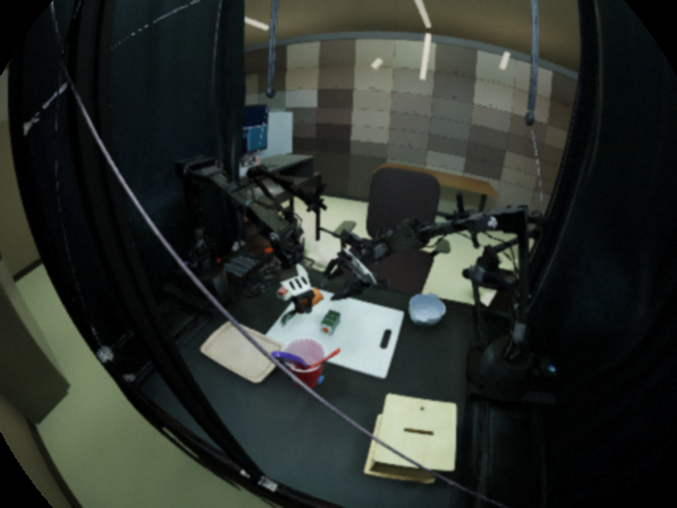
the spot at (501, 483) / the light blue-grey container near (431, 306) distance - 60.7 cm.
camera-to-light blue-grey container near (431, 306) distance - 84.9 cm.
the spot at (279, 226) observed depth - 54.6 cm.
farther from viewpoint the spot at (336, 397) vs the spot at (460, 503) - The spot at (336, 397).
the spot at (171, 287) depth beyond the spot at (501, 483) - 47.7 cm.
